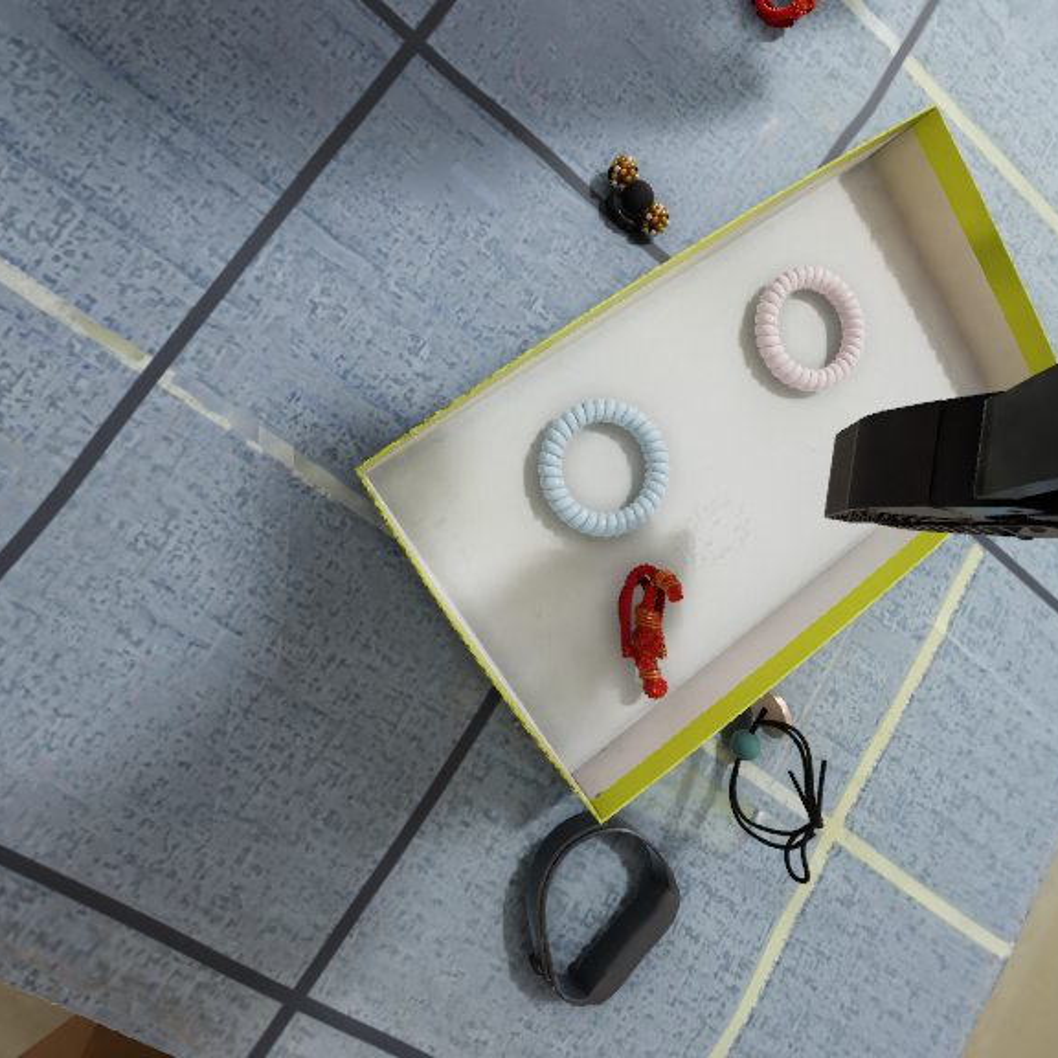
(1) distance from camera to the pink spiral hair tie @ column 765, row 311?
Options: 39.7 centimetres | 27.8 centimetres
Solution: 27.8 centimetres
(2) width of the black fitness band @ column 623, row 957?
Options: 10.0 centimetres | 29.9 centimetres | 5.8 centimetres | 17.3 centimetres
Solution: 5.8 centimetres
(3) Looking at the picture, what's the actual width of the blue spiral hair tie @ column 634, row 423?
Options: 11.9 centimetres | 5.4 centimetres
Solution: 5.4 centimetres
